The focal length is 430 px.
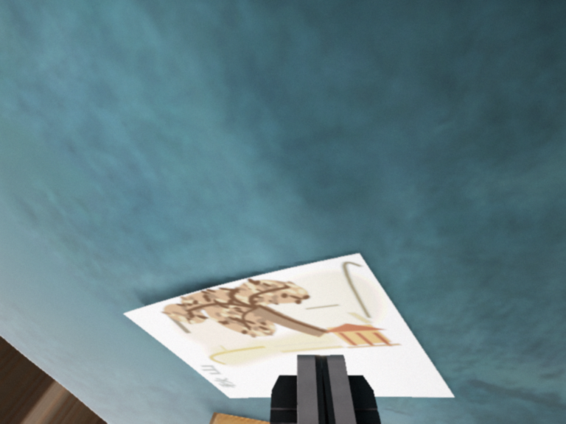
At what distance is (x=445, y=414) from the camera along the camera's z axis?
0.683ft

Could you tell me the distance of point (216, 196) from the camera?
0.540ft

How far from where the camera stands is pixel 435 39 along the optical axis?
0.103 metres

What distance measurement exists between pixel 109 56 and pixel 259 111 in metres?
0.053

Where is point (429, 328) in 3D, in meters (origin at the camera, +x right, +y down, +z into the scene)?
(0.059, 0.047, 0.172)

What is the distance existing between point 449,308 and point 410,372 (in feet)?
0.155

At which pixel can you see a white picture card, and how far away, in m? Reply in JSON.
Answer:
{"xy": [317, 297], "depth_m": 0.180}

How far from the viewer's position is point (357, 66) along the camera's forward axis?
0.374 feet

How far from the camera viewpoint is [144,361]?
0.970 ft

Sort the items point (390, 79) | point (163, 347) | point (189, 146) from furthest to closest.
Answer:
point (163, 347)
point (189, 146)
point (390, 79)

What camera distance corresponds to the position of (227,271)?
0.637ft

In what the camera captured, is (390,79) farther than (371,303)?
No

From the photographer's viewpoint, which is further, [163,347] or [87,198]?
[163,347]

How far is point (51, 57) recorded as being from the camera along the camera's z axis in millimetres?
148

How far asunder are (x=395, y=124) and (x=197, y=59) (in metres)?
0.062

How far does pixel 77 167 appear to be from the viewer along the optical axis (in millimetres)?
182

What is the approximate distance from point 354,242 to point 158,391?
0.242m

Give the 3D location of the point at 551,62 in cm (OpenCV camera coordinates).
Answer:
(6.2, -3.4, 9.8)
